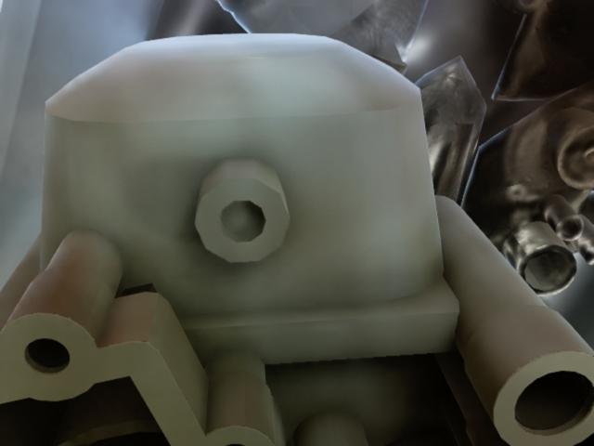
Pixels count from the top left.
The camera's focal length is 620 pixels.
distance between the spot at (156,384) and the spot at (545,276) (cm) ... 25.1
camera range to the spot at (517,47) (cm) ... 25.7
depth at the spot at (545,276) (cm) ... 27.6
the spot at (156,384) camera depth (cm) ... 5.8
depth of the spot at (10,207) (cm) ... 19.3
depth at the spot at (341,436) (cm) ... 8.7
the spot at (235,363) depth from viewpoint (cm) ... 7.1
